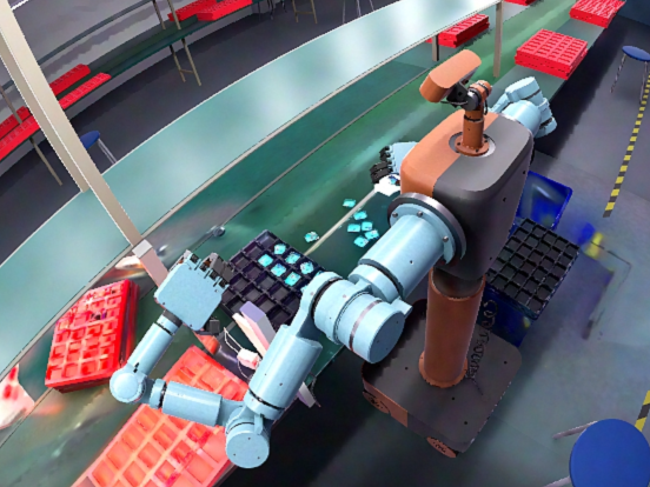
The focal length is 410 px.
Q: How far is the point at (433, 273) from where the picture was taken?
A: 102.5 cm.
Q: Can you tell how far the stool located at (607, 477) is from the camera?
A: 90.0 cm.
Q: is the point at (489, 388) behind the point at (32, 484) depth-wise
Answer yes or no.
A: Yes.
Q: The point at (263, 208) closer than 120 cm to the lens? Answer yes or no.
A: No.
